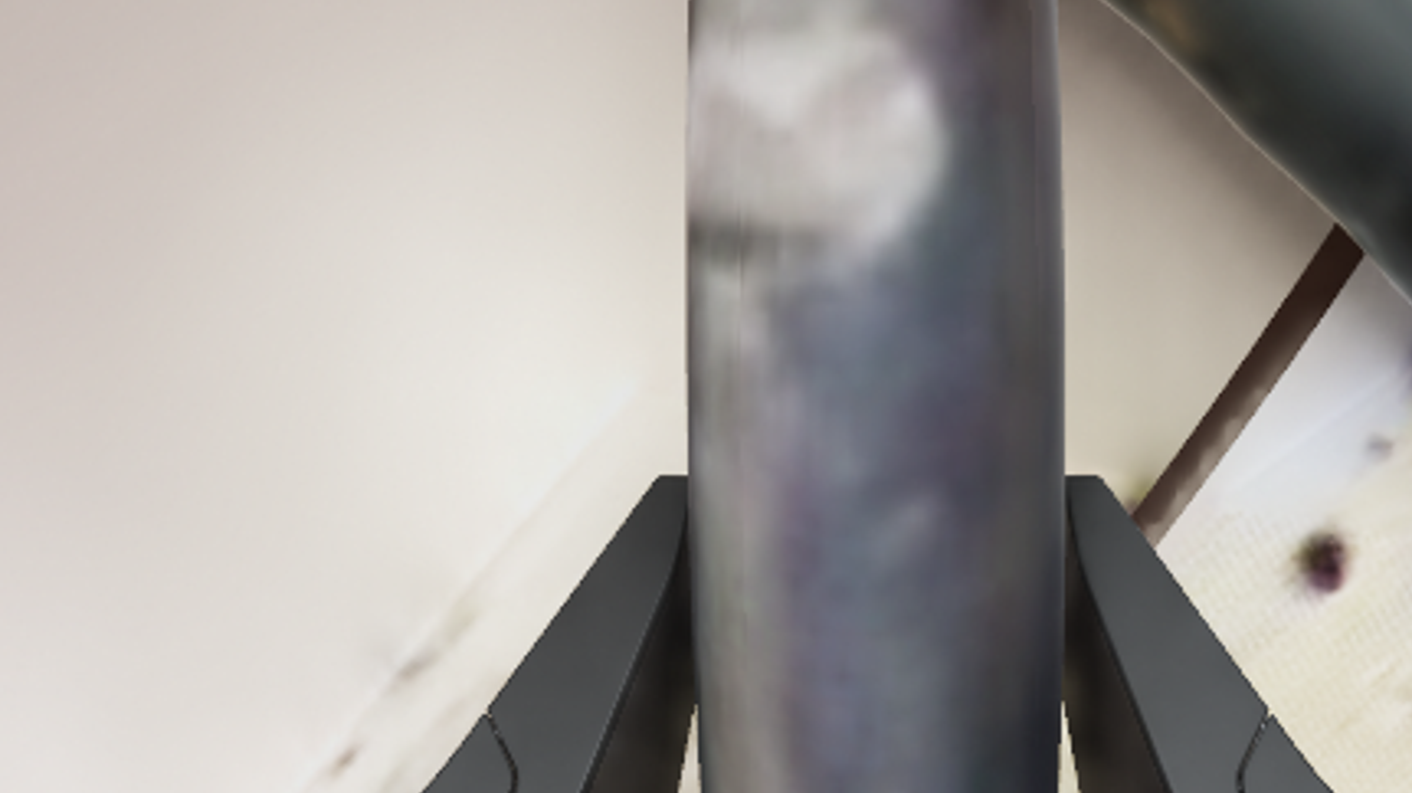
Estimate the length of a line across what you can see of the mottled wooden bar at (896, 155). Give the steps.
True size ≈ 3.4 cm
Opposite edges: (685, 155), (1060, 155)
Size in pixels = 1060 - 685 = 375 px
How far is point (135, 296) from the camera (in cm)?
20.8
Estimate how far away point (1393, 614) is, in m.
0.200
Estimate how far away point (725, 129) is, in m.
0.102
